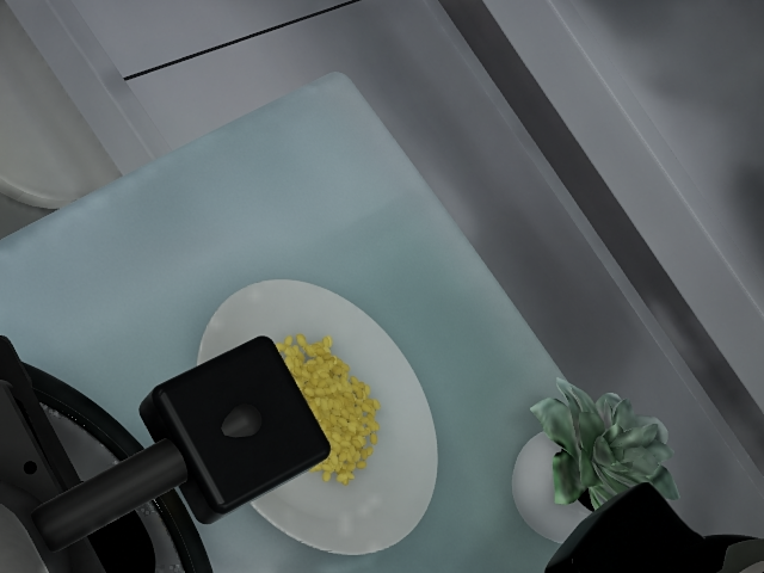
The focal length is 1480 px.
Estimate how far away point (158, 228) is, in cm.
76.6
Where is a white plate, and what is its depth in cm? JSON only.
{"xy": [308, 518], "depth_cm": 72.8}
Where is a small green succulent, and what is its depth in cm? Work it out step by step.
Pixel: (591, 472)
Opposite edges: (512, 478), (661, 421)
Span in the image = √((661 - 512)² + (478 - 421)²) = 160 px
True span ≈ 9.3 cm
Depth = focal length × true span / span in the image = 1480 × 9.3 / 160 = 86.0 cm
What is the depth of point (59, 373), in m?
0.685
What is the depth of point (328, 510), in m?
0.743
